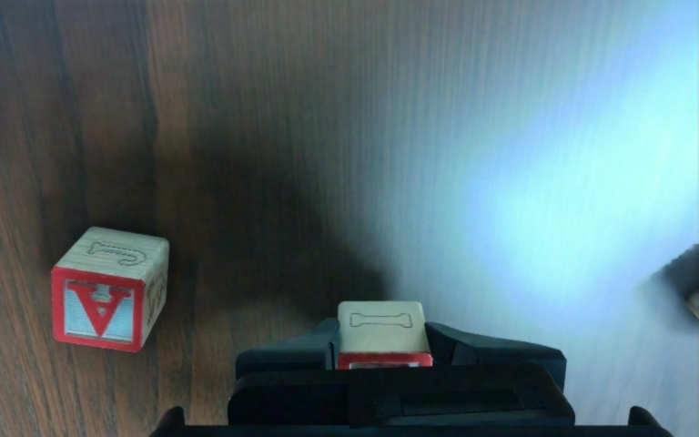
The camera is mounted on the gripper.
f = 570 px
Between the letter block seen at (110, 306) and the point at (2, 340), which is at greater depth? The point at (2, 340)
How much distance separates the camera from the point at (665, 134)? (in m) 0.198 m
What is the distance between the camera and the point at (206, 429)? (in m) 0.106 m
